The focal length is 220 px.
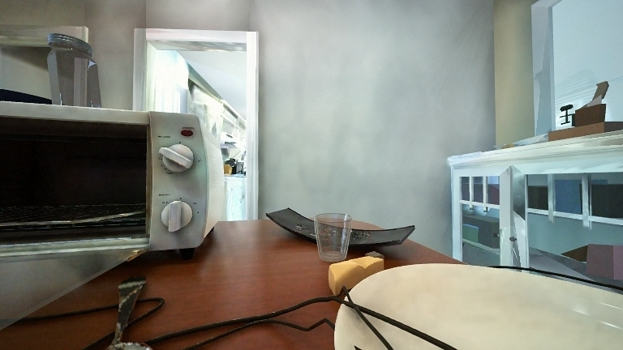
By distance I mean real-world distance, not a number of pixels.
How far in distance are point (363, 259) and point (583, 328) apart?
0.535ft

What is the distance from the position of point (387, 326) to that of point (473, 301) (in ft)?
0.294

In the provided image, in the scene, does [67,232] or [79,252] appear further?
[67,232]

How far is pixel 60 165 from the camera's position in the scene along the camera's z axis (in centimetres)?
42.0

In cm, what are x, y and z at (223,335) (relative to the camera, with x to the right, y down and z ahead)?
(-6.3, 11.4, 15.5)

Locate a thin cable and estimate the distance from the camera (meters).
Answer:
[277, 321], 0.164 meters

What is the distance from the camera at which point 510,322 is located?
16.3 cm

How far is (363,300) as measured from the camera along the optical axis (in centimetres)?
15.3

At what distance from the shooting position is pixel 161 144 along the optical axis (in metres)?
0.283

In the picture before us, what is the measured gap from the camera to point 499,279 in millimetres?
190

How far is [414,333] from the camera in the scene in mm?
115

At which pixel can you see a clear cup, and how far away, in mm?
[332, 245], 292 mm

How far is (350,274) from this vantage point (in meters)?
0.221

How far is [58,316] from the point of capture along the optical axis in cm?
17.7

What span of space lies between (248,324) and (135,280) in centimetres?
15.4

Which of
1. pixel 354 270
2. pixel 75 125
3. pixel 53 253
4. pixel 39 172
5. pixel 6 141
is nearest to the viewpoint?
pixel 354 270

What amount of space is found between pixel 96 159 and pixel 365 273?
0.546 metres

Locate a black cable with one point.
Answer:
(351,305)

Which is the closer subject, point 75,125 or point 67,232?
point 75,125

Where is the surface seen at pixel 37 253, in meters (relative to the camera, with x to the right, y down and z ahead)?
(-0.308, 0.088, 0.245)

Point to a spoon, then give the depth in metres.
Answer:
(136, 283), 0.225 metres

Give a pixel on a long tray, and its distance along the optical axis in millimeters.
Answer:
(367, 236), 373 millimeters
